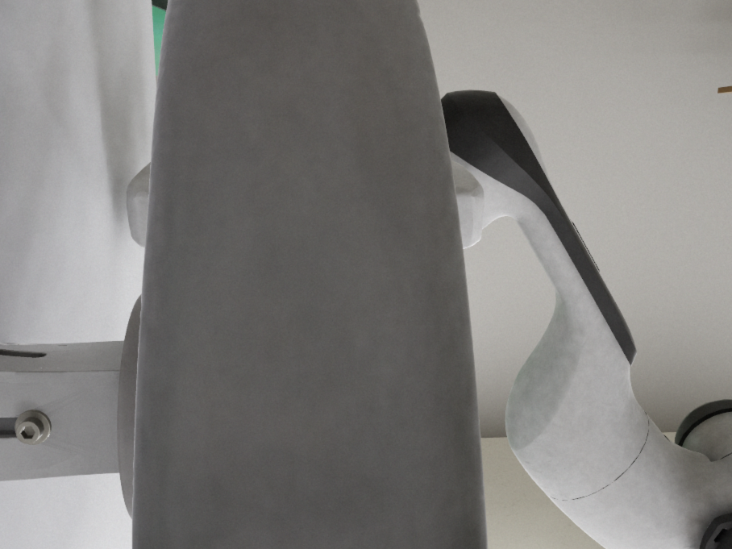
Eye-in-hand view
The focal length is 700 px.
Tell me which of the point at (243, 30) and the point at (22, 336) is more distant from the lens.
1: the point at (243, 30)
2: the point at (22, 336)

2

Depth estimate for the gray wheel located at (350, 513), please.
1: 0.160m
2: 0.333m
3: 0.037m
4: 0.077m

4

Between the point at (20, 135) and the point at (276, 89), which is at greater depth?
1: the point at (276, 89)
2: the point at (20, 135)

2

Estimate how far the point at (56, 56) lies from the gray wheel located at (350, 513) in the physical scene.
1: 0.288m
2: 0.554m

1

For this image, determine the depth of the point at (46, 222).
1: 0.202m
2: 0.288m

2

Checking: how far is the point at (86, 234) from my camera right now?
1: 0.653m
2: 0.340m

2

the point at (56, 56) further than 0.1m from cam
1: Yes
2: No

1

Please estimate how far the point at (20, 135) lies from the point at (276, 89).
1: 0.391m
2: 0.213m

2

